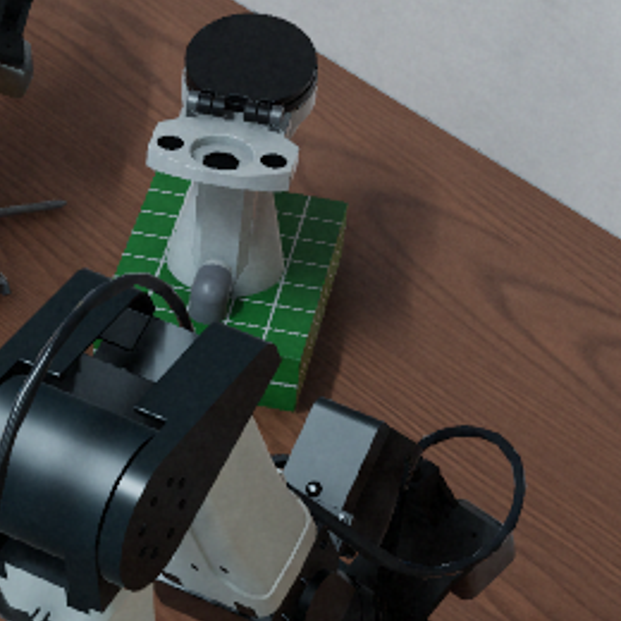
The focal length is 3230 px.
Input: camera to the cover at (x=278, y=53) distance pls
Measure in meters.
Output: 2.03
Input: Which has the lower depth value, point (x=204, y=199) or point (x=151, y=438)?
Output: point (x=151, y=438)
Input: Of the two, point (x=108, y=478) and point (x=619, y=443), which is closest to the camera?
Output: point (x=108, y=478)
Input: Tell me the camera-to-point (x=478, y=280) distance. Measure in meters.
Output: 2.16
